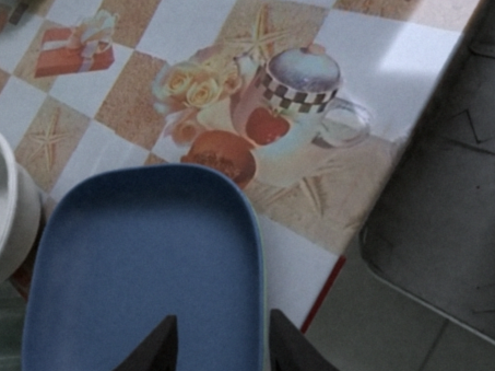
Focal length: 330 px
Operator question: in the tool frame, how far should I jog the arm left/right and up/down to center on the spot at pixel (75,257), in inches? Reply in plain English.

To line the gripper up with the spot at pixel (75,257) in its own frame, it should move 3.8 in left and 1.4 in down.

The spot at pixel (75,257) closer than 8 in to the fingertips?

yes

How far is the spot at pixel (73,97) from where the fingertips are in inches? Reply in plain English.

The gap between the jaw tips and the spot at pixel (73,97) is about 9.5 in.

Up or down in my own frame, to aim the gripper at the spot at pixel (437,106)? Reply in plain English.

For pointing at the spot at pixel (437,106), the required vertical shift in gripper coordinates is up.

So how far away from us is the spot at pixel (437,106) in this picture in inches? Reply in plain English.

From where the picture was taken, the spot at pixel (437,106) is about 16.4 in away.

